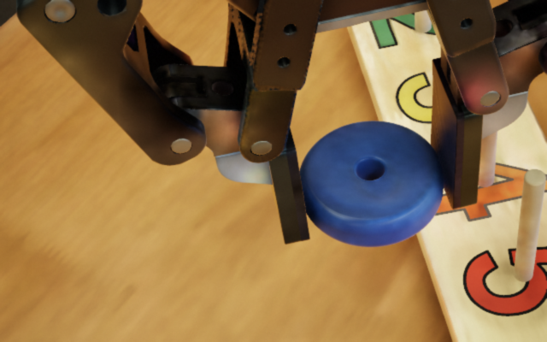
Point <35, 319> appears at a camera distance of 36.3 cm.
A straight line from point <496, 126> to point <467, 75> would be 2.9 cm long.
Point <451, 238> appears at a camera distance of 35.1 cm.
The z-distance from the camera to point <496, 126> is 25.9 cm.
